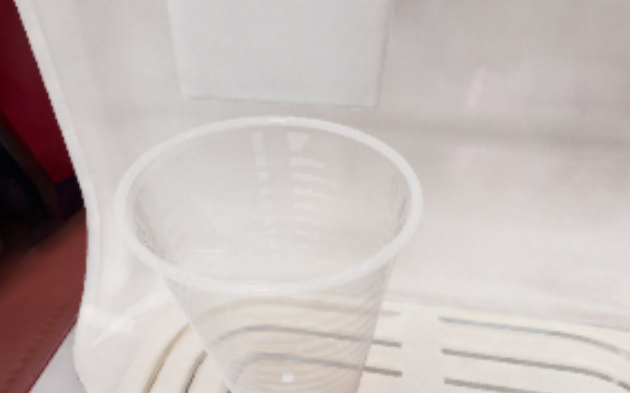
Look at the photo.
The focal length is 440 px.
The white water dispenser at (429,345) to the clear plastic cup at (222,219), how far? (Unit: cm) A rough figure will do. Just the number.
9
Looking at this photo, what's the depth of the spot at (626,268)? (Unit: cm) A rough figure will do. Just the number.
18
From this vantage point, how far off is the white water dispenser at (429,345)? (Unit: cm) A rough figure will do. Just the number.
16
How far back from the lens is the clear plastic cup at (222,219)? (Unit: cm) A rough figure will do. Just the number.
14
